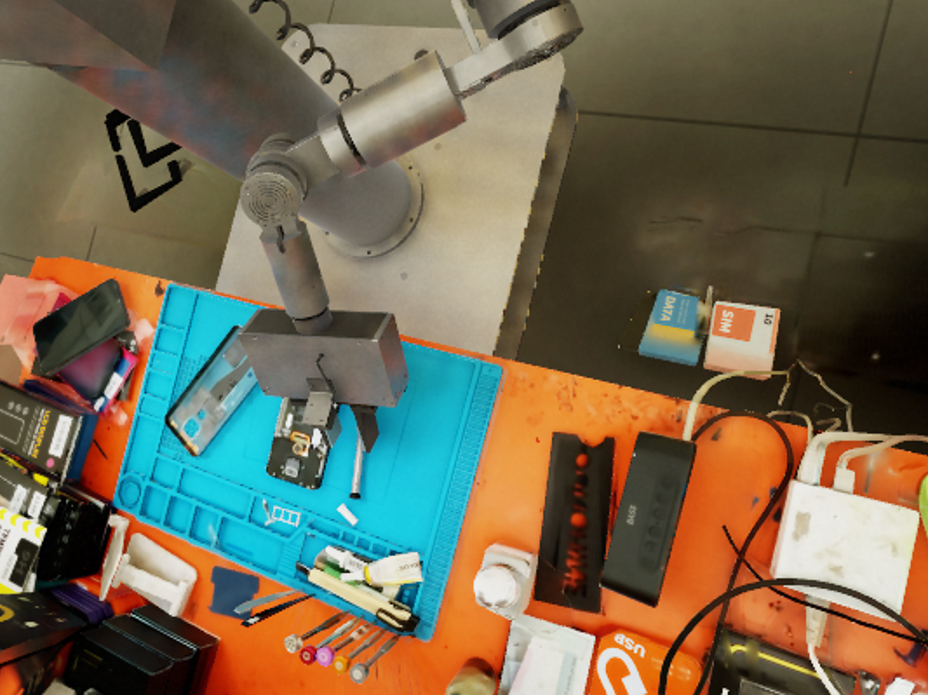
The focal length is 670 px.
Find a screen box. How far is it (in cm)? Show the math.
Position in the image: (14, 411)
Opposite edges: (15, 454), (41, 399)
Size in the image = √((41 − 15)² + (454 − 399)²) = 61 px
Physical size ≈ 8.3 cm
Distance from the camera = focal length × physical size ÷ size in the image = 670 × 8.3 ÷ 61 = 91.2 cm
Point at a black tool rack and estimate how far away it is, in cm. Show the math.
Position in the image: (575, 565)
Opposite edges: (566, 607), (584, 442)
Size in the image = √((584 − 566)² + (607 − 442)²) = 166 px
Physical size ≈ 16.2 cm
Distance from the camera = focal length × physical size ÷ size in the image = 670 × 16.2 ÷ 166 = 65.4 cm
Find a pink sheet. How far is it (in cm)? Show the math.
Position in the image: (7, 328)
Opposite edges: (12, 345), (44, 280)
Size in the image = √((44 − 12)² + (345 − 280)²) = 72 px
Physical size ≈ 11.0 cm
Distance from the camera = focal length × physical size ÷ size in the image = 670 × 11.0 ÷ 72 = 102.4 cm
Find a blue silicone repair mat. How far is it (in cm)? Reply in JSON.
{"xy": [436, 490], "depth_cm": 72.5}
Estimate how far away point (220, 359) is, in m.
0.850
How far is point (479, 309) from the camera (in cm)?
104.1
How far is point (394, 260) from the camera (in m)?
1.106
